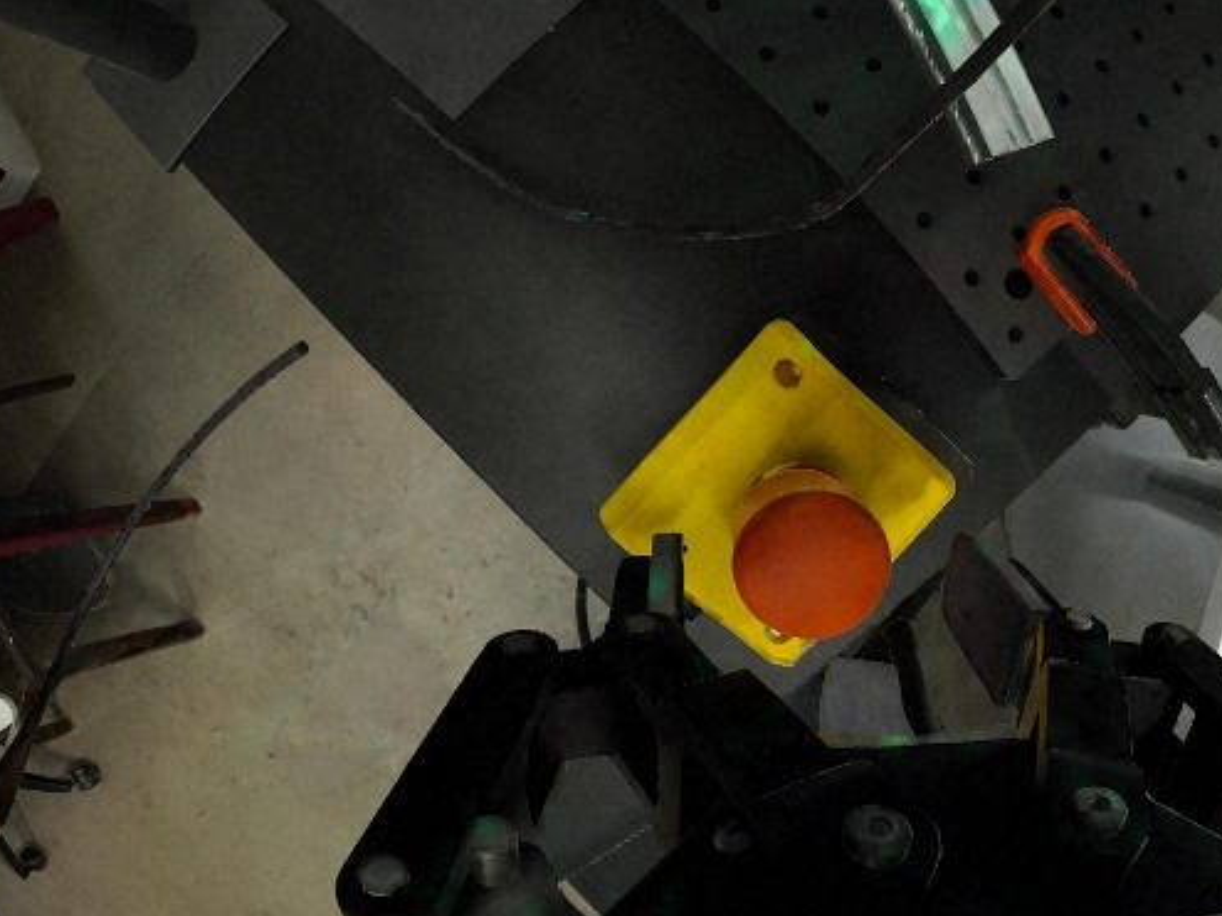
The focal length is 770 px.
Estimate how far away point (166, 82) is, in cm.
22.8
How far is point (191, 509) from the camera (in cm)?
111.2
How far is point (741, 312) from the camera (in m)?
0.251
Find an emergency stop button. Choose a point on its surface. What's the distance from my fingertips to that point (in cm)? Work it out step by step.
Where the fingertips would meet: at (815, 565), depth ≈ 16.8 cm
Emergency stop button: at (810, 586), depth ≈ 16.9 cm
Ahead = object depth - fingertip depth = 16.9 - 16.8 = 0.1 cm
Right of the fingertips ≈ -0.1 cm
Down from the fingertips ≈ 0.5 cm
Straight-line distance = sqrt(ahead^2 + right^2 + down^2) = sqrt(0.1^2 + (-0.1)^2 + 0.5^2) = 0.5 cm
